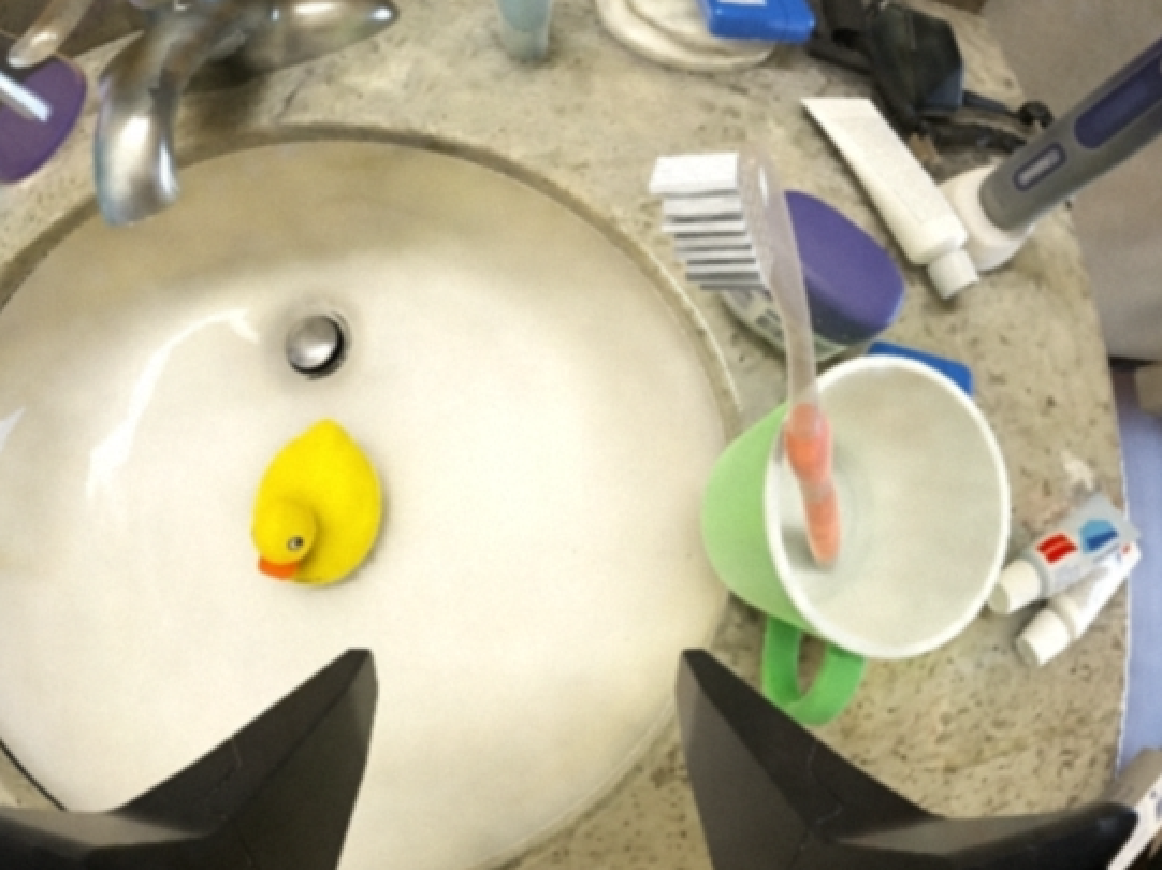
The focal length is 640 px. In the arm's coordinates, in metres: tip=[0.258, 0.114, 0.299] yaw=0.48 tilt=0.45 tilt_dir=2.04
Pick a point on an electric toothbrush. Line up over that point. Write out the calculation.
Electric toothbrush: pixel (1032, 168)
Where the gripper would land: (532, 589)
Offset right in the image ~ 0.197 m
Offset up in the image ~ 0.167 m
Image right, in the arm's axes = (cos(yaw), sin(yaw)) = (cos(0.48), sin(0.48)) = (0.887, 0.462)
Image up, in the arm's axes = (-sin(yaw), cos(yaw)) = (-0.462, 0.887)
Move = offset right * image right + offset up * image up = 0.197 * (0.887, 0.462) + 0.167 * (-0.462, 0.887) = (0.098, 0.239) m
Target = tip + move = (0.258, 0.114) + (0.098, 0.239) = (0.356, 0.353) m
Distance to move = sqrt(0.098**2 + 0.239**2) = 0.258 m
Lined up before the move (within 0.02 m)? 0.258 >= 0.02, so no
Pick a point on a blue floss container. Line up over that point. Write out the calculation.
Blue floss container: pixel (727, 11)
Where the gripper would land: (532, 589)
Offset right in the image ~ 0.084 m
Offset up in the image ~ 0.246 m
Image right, in the arm's axes = (cos(yaw), sin(yaw)) = (cos(0.48), sin(0.48)) = (0.887, 0.462)
Image up, in the arm's axes = (-sin(yaw), cos(yaw)) = (-0.462, 0.887)
Move = offset right * image right + offset up * image up = 0.084 * (0.887, 0.462) + 0.246 * (-0.462, 0.887) = (-0.039, 0.257) m
Target = tip + move = (0.258, 0.114) + (-0.039, 0.257) = (0.219, 0.371) m
Distance to move = sqrt((-0.039)**2 + 0.257**2) = 0.260 m
Lined up before the move (within 0.02 m)? 0.260 >= 0.02, so no
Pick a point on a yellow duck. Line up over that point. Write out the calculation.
Yellow duck: pixel (318, 518)
Where the gripper would land: (532, 589)
Offset right in the image ~ -0.110 m
Offset up in the image ~ 0.037 m
Image right, in the arm's axes = (cos(yaw), sin(yaw)) = (cos(0.48), sin(0.48)) = (0.887, 0.462)
Image up, in the arm's axes = (-sin(yaw), cos(yaw)) = (-0.462, 0.887)
Move = offset right * image right + offset up * image up = -0.110 * (0.887, 0.462) + 0.037 * (-0.462, 0.887) = (-0.115, -0.018) m
Target = tip + move = (0.258, 0.114) + (-0.115, -0.018) = (0.143, 0.096) m
Distance to move = sqrt((-0.115)**2 + (-0.018)**2) = 0.116 m
Lined up before the move (within 0.02 m)? 0.116 >= 0.02, so no
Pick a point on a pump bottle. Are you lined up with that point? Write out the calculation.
Pump bottle: pixel (16, 106)
Where the gripper would land: (532, 589)
Offset right in the image ~ -0.252 m
Offset up in the image ~ 0.234 m
Image right, in the arm's axes = (cos(yaw), sin(yaw)) = (cos(0.48), sin(0.48)) = (0.887, 0.462)
Image up, in the arm's axes = (-sin(yaw), cos(yaw)) = (-0.462, 0.887)
Move = offset right * image right + offset up * image up = -0.252 * (0.887, 0.462) + 0.234 * (-0.462, 0.887) = (-0.332, 0.091) m
Target = tip + move = (0.258, 0.114) + (-0.332, 0.091) = (-0.074, 0.205) m
Distance to move = sqrt((-0.332)**2 + 0.091**2) = 0.344 m
Lined up (within 0.02 m)? 0.344 >= 0.02, so no
